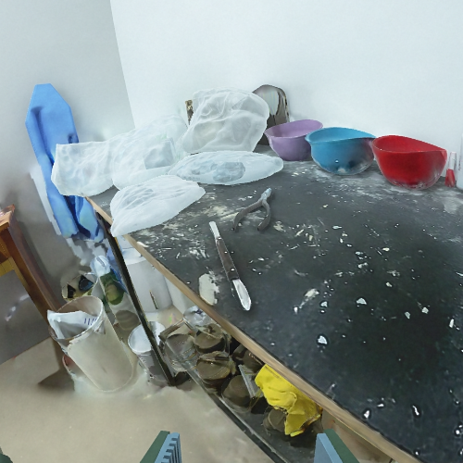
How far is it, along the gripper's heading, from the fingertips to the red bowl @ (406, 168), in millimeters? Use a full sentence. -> The approach depth from the fingertips to the red bowl @ (406, 168) is about 255 mm.
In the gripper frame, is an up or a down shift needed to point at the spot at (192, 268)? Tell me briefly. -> Go up.
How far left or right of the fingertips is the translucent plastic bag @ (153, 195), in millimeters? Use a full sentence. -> Measured sideways from the fingers, the position of the translucent plastic bag @ (153, 195) is 135 mm to the left.
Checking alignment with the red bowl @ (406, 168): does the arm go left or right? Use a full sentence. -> With the gripper as reference, the red bowl @ (406, 168) sits to the right.
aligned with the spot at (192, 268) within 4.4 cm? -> no
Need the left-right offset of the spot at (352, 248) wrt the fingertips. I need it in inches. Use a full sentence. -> The side-to-side move that centers the gripper on the spot at (352, 248) is 4.6 in to the right.
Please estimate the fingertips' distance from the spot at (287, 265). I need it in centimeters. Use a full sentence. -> The distance from the fingertips to the spot at (287, 265) is 20.9 cm.
